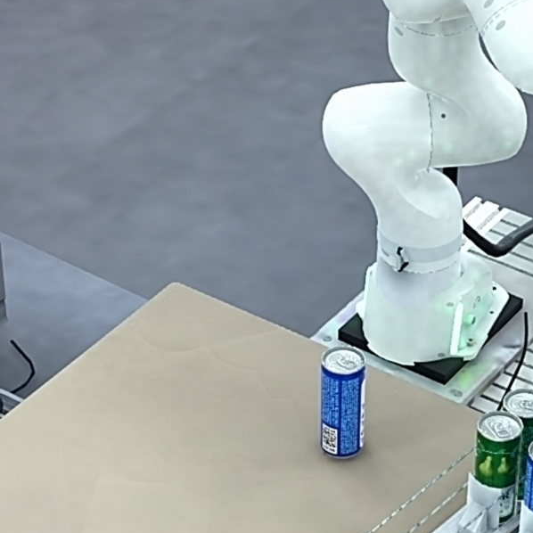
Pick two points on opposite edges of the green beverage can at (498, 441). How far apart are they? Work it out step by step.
Real size ≈ 8.8 cm
Edge pixels: (495, 487), (501, 411)
Size in the image = √((501 − 495)² + (487 − 411)²) = 76 px
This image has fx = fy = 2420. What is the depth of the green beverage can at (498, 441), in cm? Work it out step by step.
Distance from the camera = focal length × real size ÷ size in the image = 2420 × 8.8 ÷ 76 = 280.2 cm
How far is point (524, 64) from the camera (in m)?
2.62
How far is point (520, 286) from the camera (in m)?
3.38
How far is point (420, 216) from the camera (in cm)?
308.4
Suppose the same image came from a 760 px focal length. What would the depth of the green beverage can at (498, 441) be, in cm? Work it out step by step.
Distance from the camera = focal length × real size ÷ size in the image = 760 × 8.8 ÷ 76 = 88.0 cm
